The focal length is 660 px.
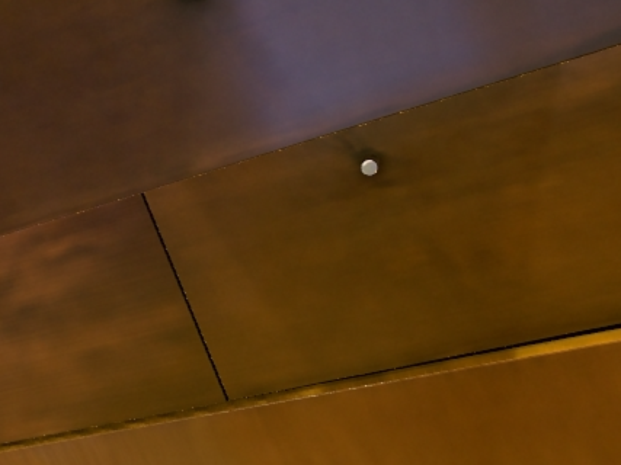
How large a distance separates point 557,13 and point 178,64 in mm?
123

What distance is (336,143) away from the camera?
46.9 cm

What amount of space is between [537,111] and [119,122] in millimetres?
298

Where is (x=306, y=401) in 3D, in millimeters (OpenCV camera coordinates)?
(-4, 137, 533)

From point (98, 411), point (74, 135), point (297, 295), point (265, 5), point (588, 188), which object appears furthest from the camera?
point (98, 411)

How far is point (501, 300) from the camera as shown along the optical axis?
19.08 inches

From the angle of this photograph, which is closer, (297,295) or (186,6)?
(186,6)

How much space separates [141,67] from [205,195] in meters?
0.272

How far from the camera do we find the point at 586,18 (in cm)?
20.0

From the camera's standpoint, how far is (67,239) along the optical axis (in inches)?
21.05

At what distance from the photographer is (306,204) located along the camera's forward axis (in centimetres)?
48.8

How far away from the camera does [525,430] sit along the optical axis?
502 mm

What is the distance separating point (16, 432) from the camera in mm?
615

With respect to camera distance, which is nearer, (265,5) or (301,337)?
(265,5)

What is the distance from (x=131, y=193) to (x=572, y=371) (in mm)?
363

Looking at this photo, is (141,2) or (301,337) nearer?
(141,2)

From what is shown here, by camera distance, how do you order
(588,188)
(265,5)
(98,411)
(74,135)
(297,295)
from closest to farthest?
(265,5), (74,135), (588,188), (297,295), (98,411)

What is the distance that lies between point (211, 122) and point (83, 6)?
5.8cm

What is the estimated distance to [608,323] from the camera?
47.6 cm

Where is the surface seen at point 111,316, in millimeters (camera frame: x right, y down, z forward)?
(-167, 70, 552)

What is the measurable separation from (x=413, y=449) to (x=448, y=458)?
0.091 ft

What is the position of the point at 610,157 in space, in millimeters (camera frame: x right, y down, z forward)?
(197, -49, 439)

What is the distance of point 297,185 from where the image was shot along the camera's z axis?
48.4 cm
